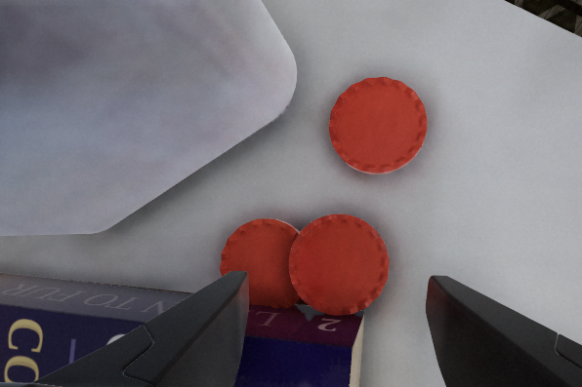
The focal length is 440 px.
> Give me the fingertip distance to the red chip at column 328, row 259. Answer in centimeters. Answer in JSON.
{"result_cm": 3.2}
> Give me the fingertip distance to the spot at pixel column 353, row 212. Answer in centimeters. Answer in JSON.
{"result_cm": 4.5}
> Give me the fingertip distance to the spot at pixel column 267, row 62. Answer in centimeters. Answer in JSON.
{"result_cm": 6.2}
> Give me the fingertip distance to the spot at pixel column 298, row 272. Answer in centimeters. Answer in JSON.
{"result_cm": 3.2}
